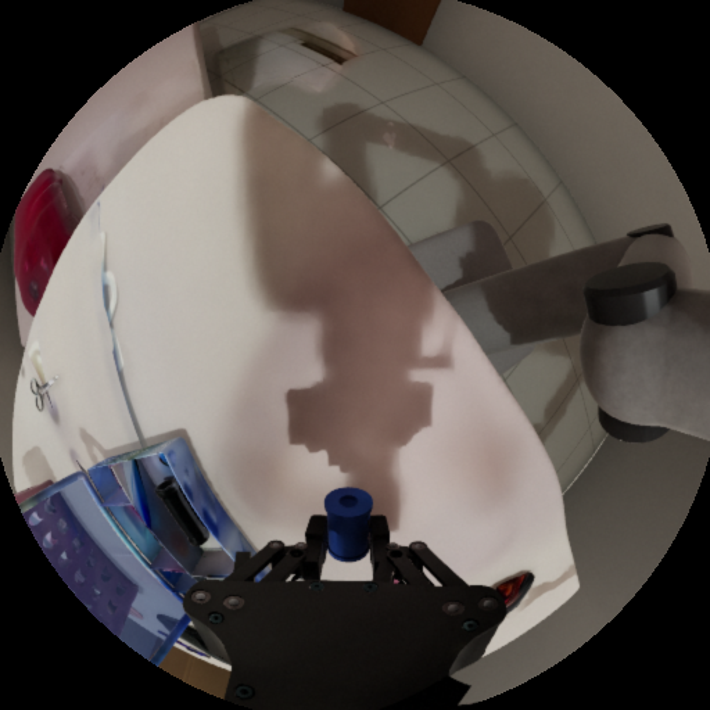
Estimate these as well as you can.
Input: Relative to the thread spool at 350,545, how far back does the surface at 474,322 sit in mm?
Output: 390
Input: Is the surface at 479,329 in excess of 700 mm from the lens? Write 1 for yes and 0 for no.
Output: 0
Input: Depth reading at the surface at 418,624 in mm?
Output: 36
Input: What's the distance to the surface at 613,291 from the camera position in mm?
Output: 118
Input: Need depth of the surface at 631,298 from the camera. Give it in mm.
Output: 103
